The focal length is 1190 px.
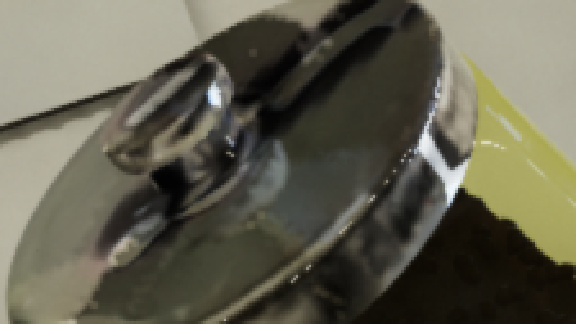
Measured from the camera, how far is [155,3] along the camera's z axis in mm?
460

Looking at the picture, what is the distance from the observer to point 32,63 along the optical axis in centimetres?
45.2

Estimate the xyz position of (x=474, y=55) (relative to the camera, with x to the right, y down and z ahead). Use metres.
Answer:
(0.072, -0.041, 0.465)

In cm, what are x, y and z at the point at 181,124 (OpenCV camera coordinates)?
(-2.4, -0.8, 26.3)

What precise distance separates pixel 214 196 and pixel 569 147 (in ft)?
0.74

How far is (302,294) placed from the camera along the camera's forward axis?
234 millimetres

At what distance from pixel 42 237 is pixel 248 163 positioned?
68 millimetres

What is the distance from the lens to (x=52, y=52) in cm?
45.3

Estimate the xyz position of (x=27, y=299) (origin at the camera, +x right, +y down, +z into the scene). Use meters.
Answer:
(-0.063, 0.033, 0.286)

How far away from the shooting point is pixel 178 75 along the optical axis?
279mm

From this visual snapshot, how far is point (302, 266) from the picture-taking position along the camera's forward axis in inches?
9.18

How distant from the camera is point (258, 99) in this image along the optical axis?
29.0cm

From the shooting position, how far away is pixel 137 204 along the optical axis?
0.28m

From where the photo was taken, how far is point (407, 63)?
0.874 feet
